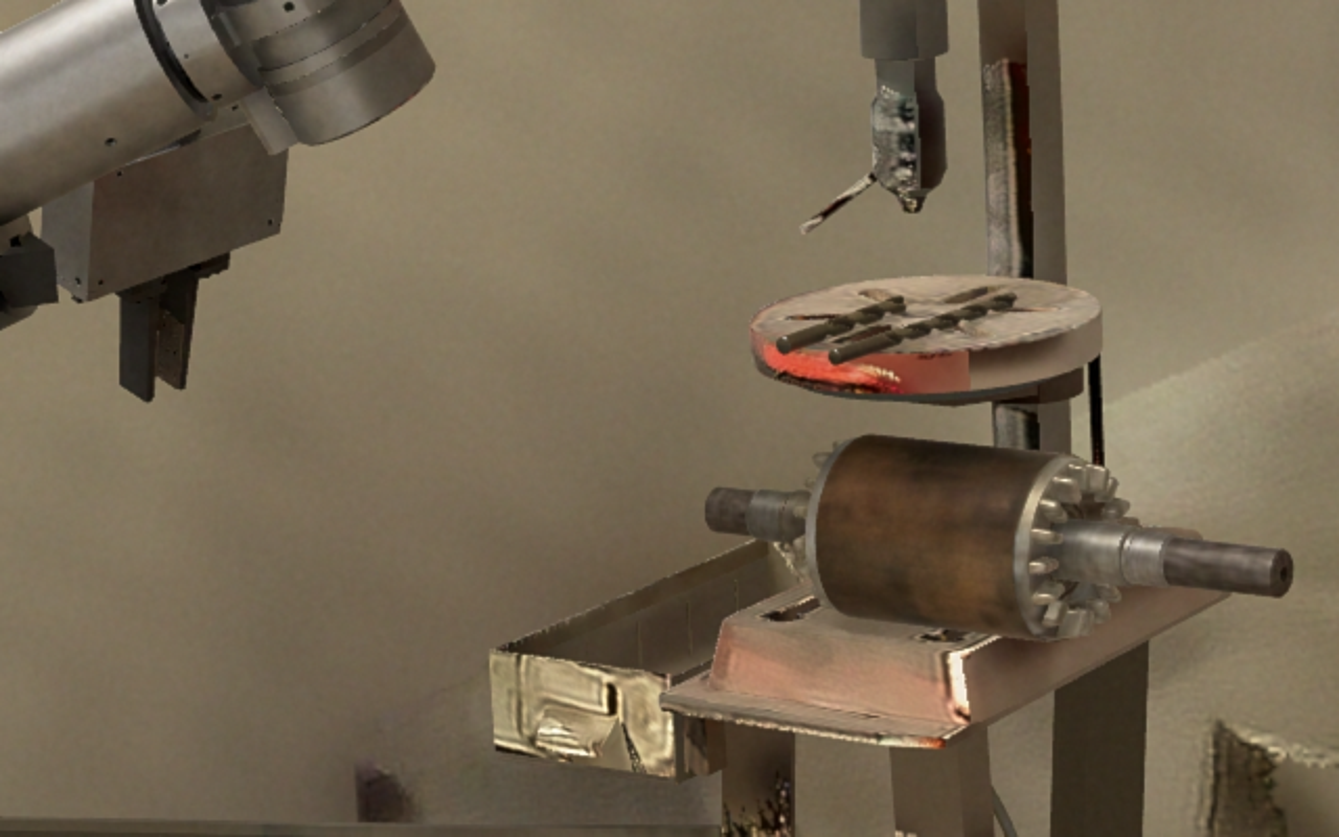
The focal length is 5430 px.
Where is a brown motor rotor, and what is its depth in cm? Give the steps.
Pixel: (946, 499)
Edges: (987, 633), (1010, 448)
Span in the image = √((1010 - 987)² + (633 - 448)²) = 186 px
Actual span ≈ 10.6 cm
Depth = focal length × actual span / span in the image = 5430 × 10.6 / 186 = 309.5 cm
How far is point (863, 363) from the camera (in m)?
3.02
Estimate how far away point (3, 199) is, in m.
2.54
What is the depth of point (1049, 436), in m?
3.23
